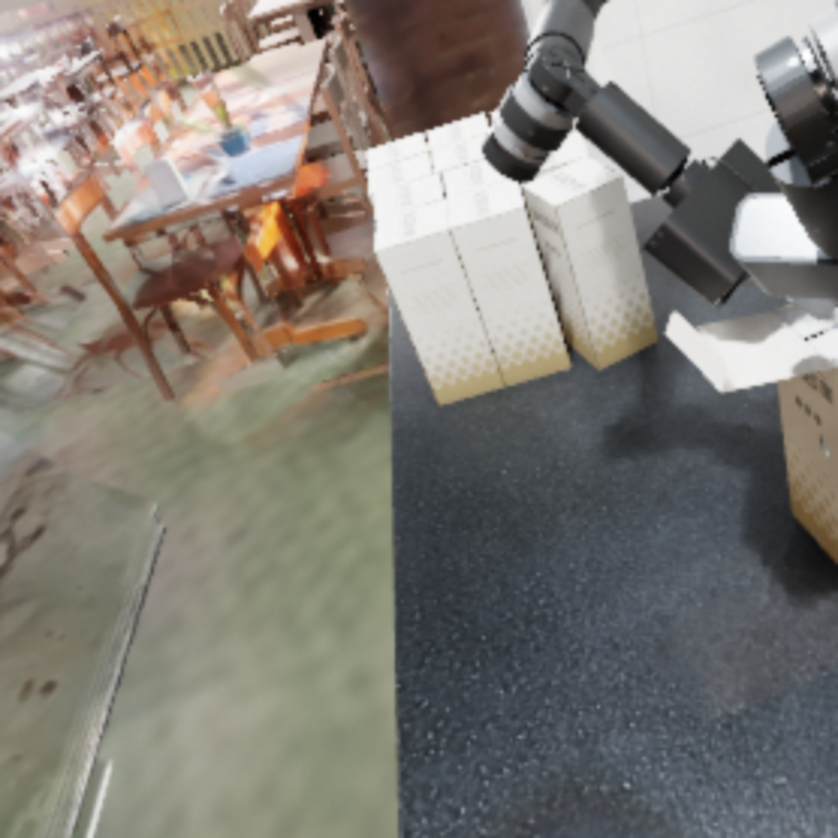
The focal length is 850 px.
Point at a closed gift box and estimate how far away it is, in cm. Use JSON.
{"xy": [613, 327], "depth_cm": 114.8}
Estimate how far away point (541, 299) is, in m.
1.13
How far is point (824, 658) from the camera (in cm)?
74.3
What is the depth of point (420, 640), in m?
0.88
